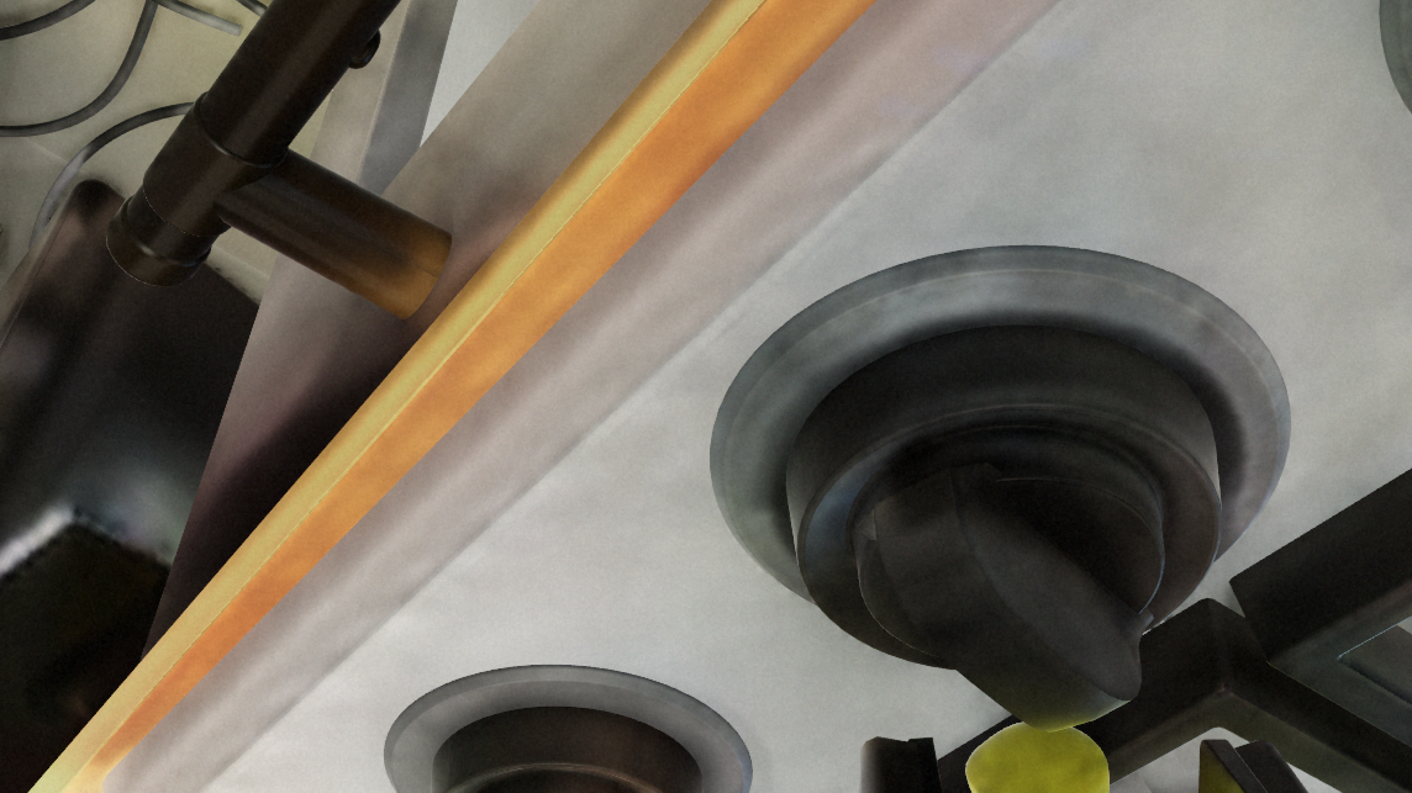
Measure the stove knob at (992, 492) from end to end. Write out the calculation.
Real size ≈ 4.5 cm
Edge pixels: (817, 405), (1193, 592)
Apparent size = √((1193 − 817)² + (592 − 405)²) = 420 px
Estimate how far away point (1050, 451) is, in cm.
15.1
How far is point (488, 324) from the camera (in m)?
0.176
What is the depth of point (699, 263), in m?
0.159
